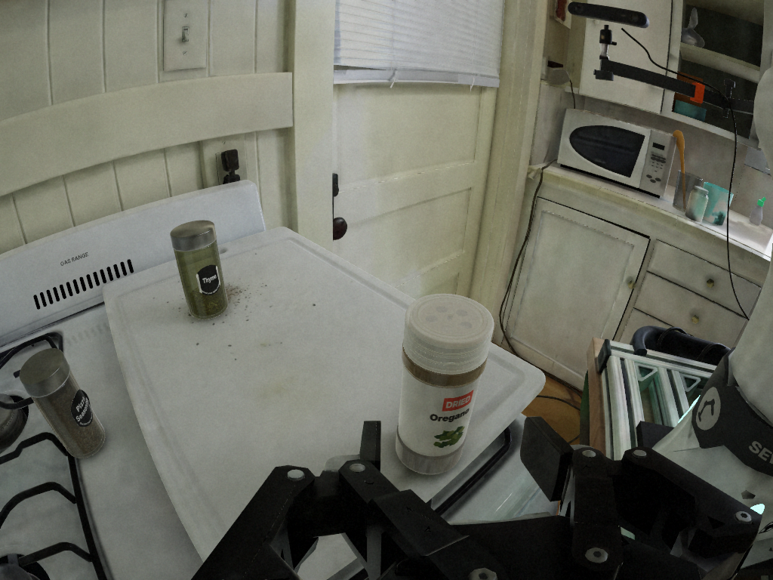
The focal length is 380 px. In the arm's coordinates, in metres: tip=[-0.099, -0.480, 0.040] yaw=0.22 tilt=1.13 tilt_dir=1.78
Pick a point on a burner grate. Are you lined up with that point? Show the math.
Burner grate: at (8, 456)
Where the gripper would land if lowered vertically: (422, 540)
Offset right in the image ~ -0.351 m
Offset up in the image ~ -0.006 m (as if seen from straight overhead; perspective puts the point's pixel above the landing spot)
Image right, in the arm's axes = (cos(yaw), sin(yaw)) = (cos(0.22), sin(0.22)) = (0.976, 0.218)
Image up, in the arm's axes = (-sin(yaw), cos(yaw)) = (-0.218, 0.976)
Move = offset right * image right + offset up * image up = -0.351 * (0.976, 0.218) + (-0.006) * (-0.218, 0.976) = (-0.341, -0.082) m
Goal = tip + move = (-0.099, -0.480) + (-0.341, -0.082) = (-0.440, -0.562) m
Distance to move = sqrt((-0.341)**2 + (-0.082)**2) = 0.351 m
Lined up (within 0.02 m)? 0.351 >= 0.02, so no
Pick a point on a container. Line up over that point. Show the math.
Container: at (453, 334)
Where the gripper would land if lowered vertically: (422, 540)
Offset right in the image ~ 0.001 m
Offset up in the image ~ 0.033 m
Image right, in the arm's axes = (cos(yaw), sin(yaw)) = (cos(0.22), sin(0.22)) = (0.976, 0.218)
Image up, in the arm's axes = (-sin(yaw), cos(yaw)) = (-0.218, 0.976)
Move = offset right * image right + offset up * image up = 0.001 * (0.976, 0.218) + 0.033 * (-0.218, 0.976) = (-0.006, 0.032) m
Goal = tip + move = (-0.099, -0.480) + (-0.006, 0.032) = (-0.105, -0.448) m
Distance to move = sqrt((-0.006)**2 + 0.032**2) = 0.033 m
Lined up before moving (within 0.02 m)? 0.033 >= 0.02, so no
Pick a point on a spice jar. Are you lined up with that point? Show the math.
Spice jar: at (441, 409)
Where the gripper would land if lowered vertically: (422, 540)
Offset right in the image ~ 0.000 m
Offset up in the image ~ 0.027 m
Image right, in the arm's axes = (cos(yaw), sin(yaw)) = (cos(0.22), sin(0.22)) = (0.976, 0.218)
Image up, in the arm's axes = (-sin(yaw), cos(yaw)) = (-0.218, 0.976)
Move = offset right * image right + offset up * image up = 0.000 * (0.976, 0.218) + 0.027 * (-0.218, 0.976) = (-0.006, 0.026) m
Goal = tip + move = (-0.099, -0.480) + (-0.006, 0.026) = (-0.105, -0.454) m
Distance to move = sqrt((-0.006)**2 + 0.026**2) = 0.027 m
Lined up (within 0.02 m)? 0.027 >= 0.02, so no
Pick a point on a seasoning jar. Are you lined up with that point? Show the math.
Seasoning jar: at (84, 437)
Where the gripper would land if lowered vertically: (422, 540)
Offset right in the image ~ -0.272 m
Offset up in the image ~ 0.037 m
Image right, in the arm's axes = (cos(yaw), sin(yaw)) = (cos(0.22), sin(0.22)) = (0.976, 0.218)
Image up, in the arm's axes = (-sin(yaw), cos(yaw)) = (-0.218, 0.976)
Move = offset right * image right + offset up * image up = -0.272 * (0.976, 0.218) + 0.037 * (-0.218, 0.976) = (-0.274, -0.023) m
Goal = tip + move = (-0.099, -0.480) + (-0.274, -0.023) = (-0.373, -0.503) m
Distance to move = sqrt((-0.274)**2 + (-0.023)**2) = 0.275 m
Lined up (within 0.02 m)? 0.275 >= 0.02, so no
